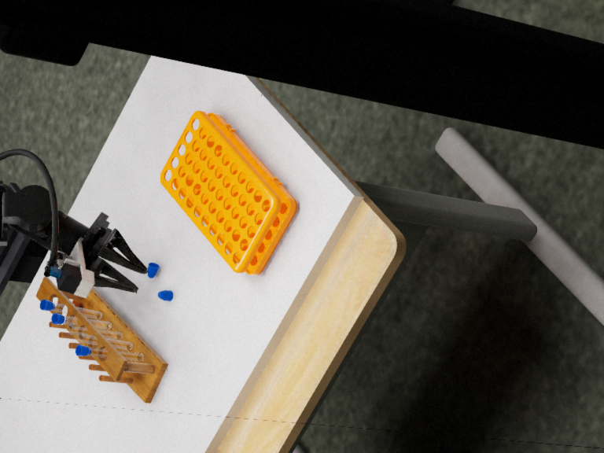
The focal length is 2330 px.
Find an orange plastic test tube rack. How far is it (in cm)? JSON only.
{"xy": [237, 203], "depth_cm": 323.2}
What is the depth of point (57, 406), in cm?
355.0
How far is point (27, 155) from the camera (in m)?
3.258
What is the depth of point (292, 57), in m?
1.802
